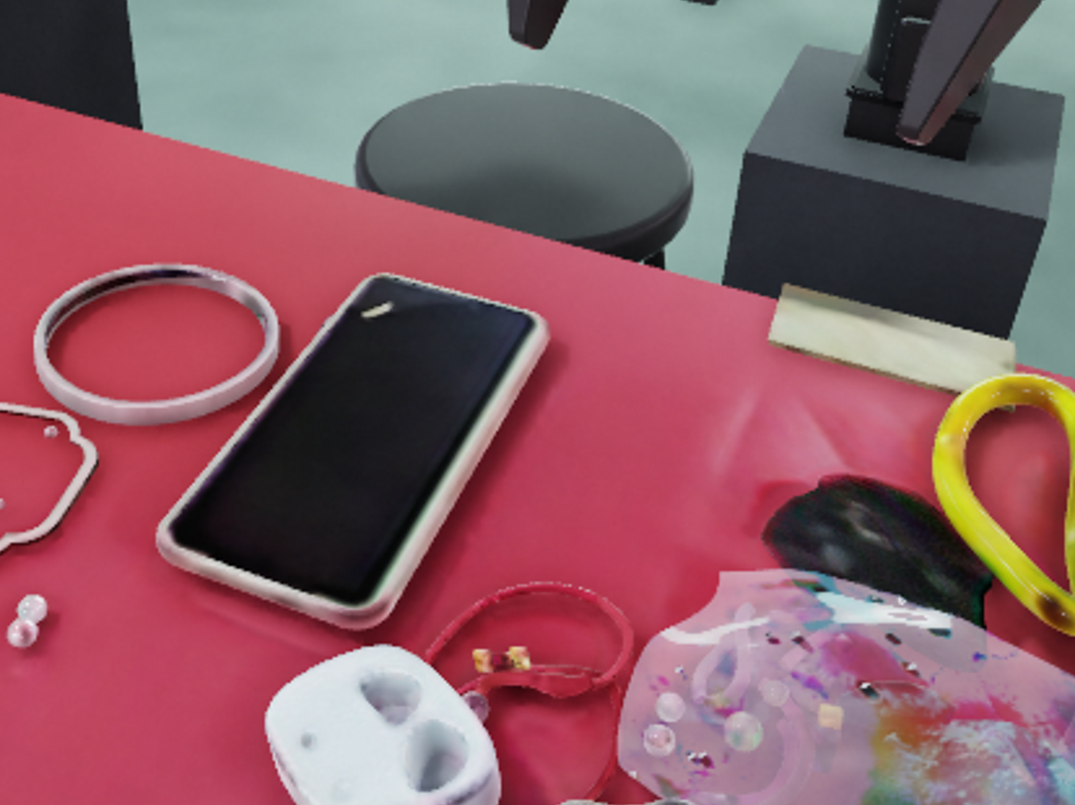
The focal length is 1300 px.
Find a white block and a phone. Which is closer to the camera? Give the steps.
White block: pixel (393, 754), depth ≈ 32.4 cm
Phone: pixel (398, 354), depth ≈ 47.3 cm
Comparison: 32.4 < 47.3
Closer to the camera: white block
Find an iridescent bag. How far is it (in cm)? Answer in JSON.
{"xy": [873, 767], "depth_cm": 33.3}
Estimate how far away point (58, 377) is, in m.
0.463
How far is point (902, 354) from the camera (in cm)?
49.4
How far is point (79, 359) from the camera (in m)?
0.484
